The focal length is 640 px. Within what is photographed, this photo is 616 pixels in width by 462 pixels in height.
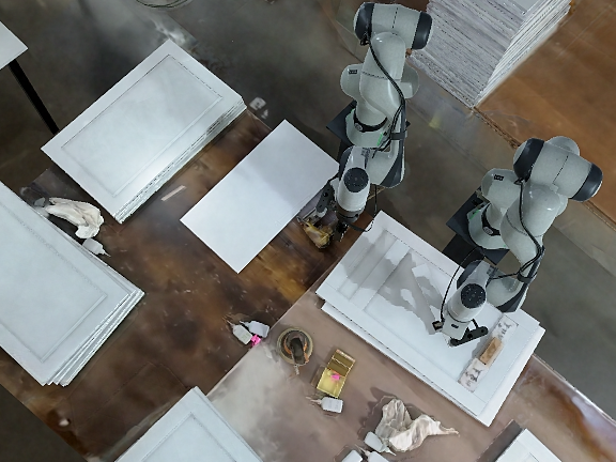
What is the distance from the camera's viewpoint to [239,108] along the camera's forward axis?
2446 millimetres

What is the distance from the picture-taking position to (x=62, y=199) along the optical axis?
7.460ft

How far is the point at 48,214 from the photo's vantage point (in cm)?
228.7

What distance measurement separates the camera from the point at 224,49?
3580 mm

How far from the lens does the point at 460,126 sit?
331.6 centimetres

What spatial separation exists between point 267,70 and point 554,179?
7.239ft

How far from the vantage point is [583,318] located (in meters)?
3.153

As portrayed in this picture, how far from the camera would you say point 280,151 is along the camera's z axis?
2411 mm

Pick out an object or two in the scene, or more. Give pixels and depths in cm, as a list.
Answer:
- white panel (31, 268): 211.8 cm
- dirty rag (402, 434): 203.8 cm
- board (491, 348): 216.2 cm

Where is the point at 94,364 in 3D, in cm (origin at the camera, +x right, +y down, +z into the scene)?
(-71.3, 44.5, 210.8)

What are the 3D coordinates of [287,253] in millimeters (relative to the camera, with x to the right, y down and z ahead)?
(-75, 82, 2287)

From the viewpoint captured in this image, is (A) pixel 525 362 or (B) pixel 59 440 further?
(B) pixel 59 440

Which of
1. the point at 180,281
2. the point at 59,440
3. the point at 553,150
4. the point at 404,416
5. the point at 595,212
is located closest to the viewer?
the point at 553,150

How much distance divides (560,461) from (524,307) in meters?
1.175

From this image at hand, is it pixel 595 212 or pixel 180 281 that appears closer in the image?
pixel 180 281

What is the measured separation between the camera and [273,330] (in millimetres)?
2186

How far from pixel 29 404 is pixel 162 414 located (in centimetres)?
43.5

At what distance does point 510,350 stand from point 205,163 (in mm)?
1258
